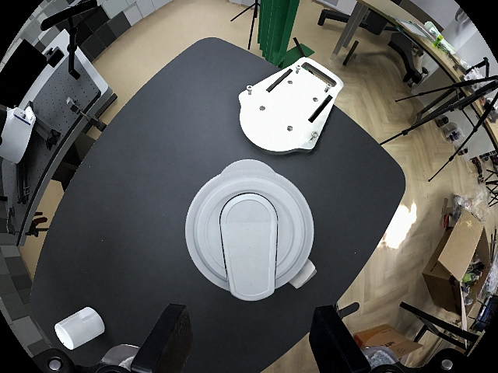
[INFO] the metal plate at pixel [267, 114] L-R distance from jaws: Right by 36 mm
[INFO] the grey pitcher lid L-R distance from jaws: Right by 10 mm
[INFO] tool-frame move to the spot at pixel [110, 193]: Left by 319 mm, up by 26 mm, forward by 296 mm
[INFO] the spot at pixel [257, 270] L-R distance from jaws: Right by 4 mm
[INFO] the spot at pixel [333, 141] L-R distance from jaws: Right by 180 mm
